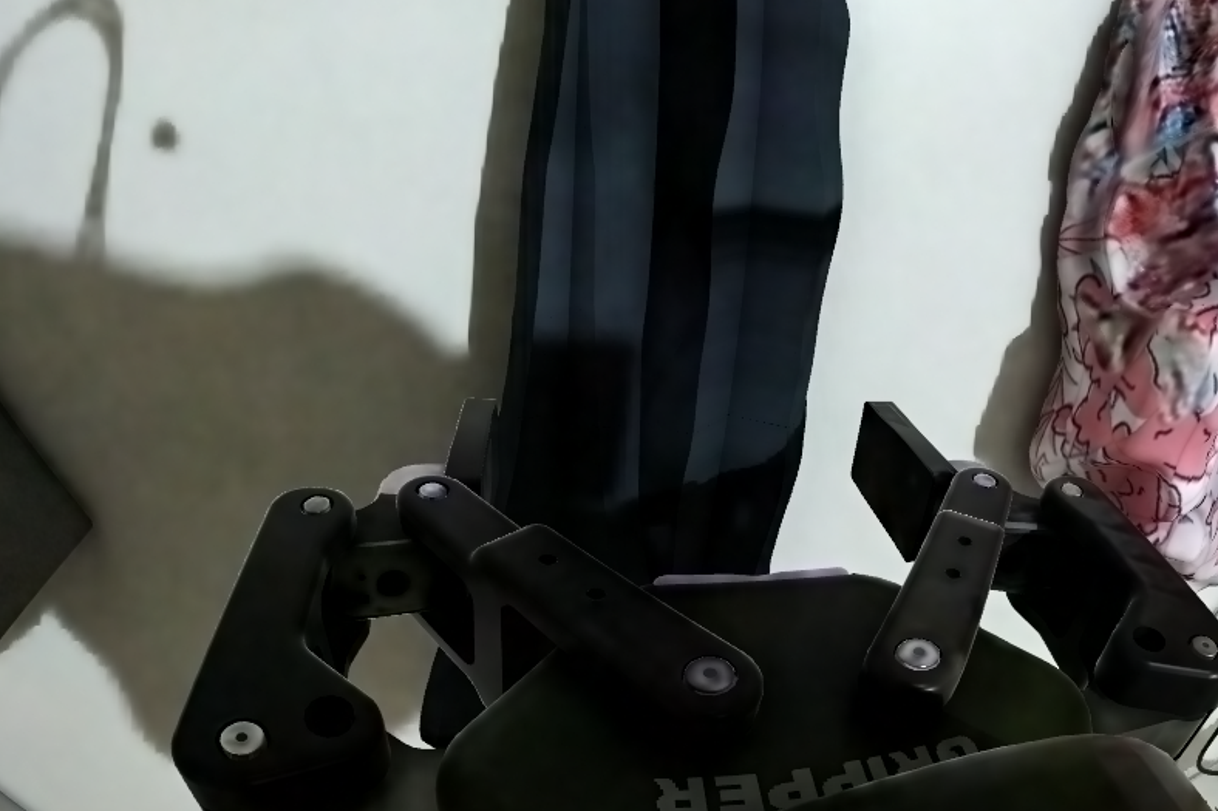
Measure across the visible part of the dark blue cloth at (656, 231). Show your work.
Real size ≈ 7.4 cm
Opposite edges: (519, 218), (834, 249)
Apparent size = √((834 - 519)² + (249 - 218)²) = 317 px
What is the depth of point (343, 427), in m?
0.21
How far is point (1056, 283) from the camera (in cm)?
19.5
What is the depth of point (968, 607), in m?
0.07
